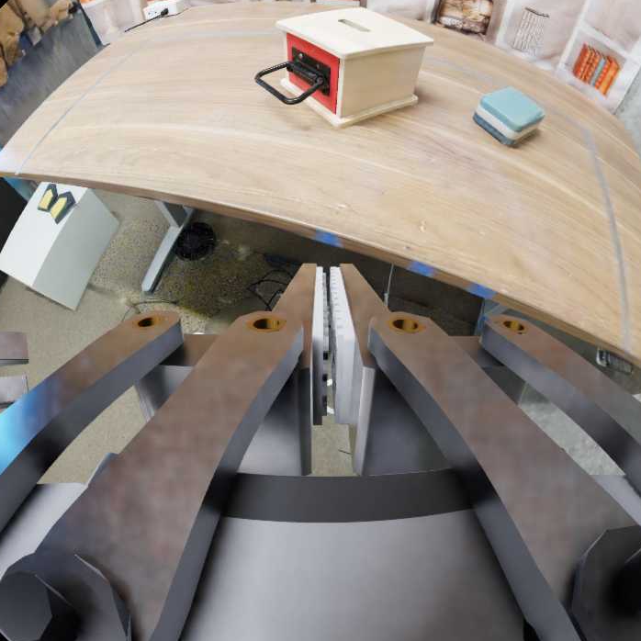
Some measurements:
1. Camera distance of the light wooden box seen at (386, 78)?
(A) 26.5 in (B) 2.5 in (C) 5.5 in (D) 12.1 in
(D) 12.1 in
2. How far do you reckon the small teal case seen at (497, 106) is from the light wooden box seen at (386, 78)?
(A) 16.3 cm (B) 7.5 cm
(A) 16.3 cm
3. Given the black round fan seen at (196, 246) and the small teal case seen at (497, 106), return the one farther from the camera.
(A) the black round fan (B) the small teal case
(A) the black round fan
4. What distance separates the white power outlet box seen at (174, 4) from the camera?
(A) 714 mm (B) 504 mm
(B) 504 mm
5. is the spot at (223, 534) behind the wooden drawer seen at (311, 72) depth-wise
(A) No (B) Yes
(A) No
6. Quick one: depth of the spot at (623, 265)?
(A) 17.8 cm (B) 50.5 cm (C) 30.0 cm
(C) 30.0 cm
